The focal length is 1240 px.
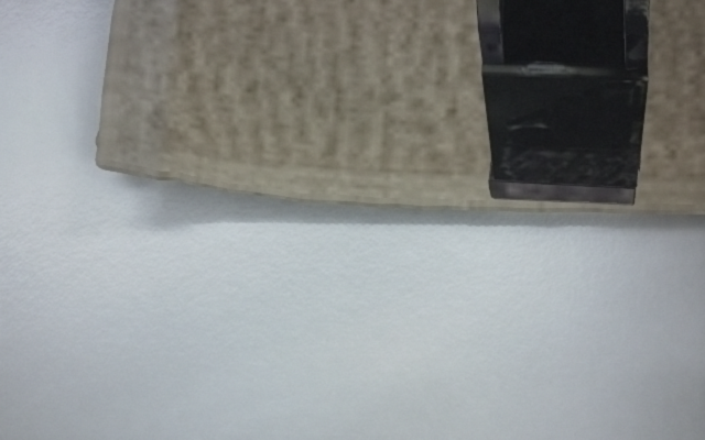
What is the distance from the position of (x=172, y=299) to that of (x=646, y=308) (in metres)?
0.126

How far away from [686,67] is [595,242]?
0.169 feet

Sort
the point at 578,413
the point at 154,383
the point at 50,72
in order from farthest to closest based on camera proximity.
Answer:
the point at 50,72 → the point at 154,383 → the point at 578,413

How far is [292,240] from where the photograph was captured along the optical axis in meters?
0.341

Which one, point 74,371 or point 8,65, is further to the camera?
point 8,65

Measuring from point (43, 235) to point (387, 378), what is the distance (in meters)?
0.109

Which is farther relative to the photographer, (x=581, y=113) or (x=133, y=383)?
(x=133, y=383)

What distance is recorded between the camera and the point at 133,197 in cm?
35.4

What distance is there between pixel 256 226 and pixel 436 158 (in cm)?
5.4

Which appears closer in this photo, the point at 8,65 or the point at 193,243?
the point at 193,243

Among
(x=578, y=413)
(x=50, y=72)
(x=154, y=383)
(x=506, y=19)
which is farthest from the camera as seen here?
(x=50, y=72)

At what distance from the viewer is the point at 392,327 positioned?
0.326m

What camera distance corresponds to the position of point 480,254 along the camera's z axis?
1.080 feet

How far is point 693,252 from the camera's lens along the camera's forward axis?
31.9 cm

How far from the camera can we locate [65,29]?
0.381 metres

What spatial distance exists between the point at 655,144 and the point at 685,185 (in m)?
0.013

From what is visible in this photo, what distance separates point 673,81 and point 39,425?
0.191 metres

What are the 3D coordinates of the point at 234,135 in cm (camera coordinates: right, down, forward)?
(-3.2, -2.3, 33.9)

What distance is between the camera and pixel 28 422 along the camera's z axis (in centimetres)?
33.4

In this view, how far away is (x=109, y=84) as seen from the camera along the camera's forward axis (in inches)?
13.36

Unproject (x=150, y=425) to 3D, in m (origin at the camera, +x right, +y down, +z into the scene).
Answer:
(-0.053, 0.054, 0.328)

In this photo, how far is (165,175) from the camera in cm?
33.7

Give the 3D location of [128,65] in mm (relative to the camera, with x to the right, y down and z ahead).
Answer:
(-61, -42, 341)
